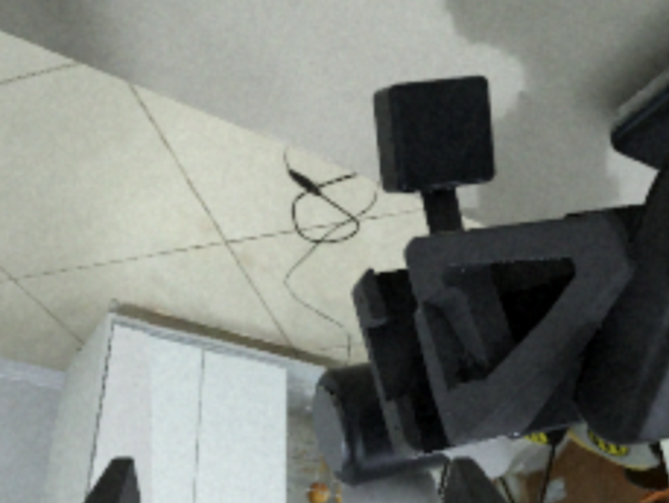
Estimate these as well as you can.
**depth from camera for pixel (x=343, y=112)
Use a full sentence.**
The distance between the lens and pixel (x=343, y=112) is 16.8 inches.

**Would you say pixel (x=501, y=410) lies more than 20 inches from where the camera is?**
no

**Which of these is closer to the viewer: pixel (x=609, y=258) or pixel (x=115, y=244)? Use a full sentence.**
Depth-wise, of pixel (x=609, y=258) and pixel (x=115, y=244), the nearer is pixel (x=609, y=258).

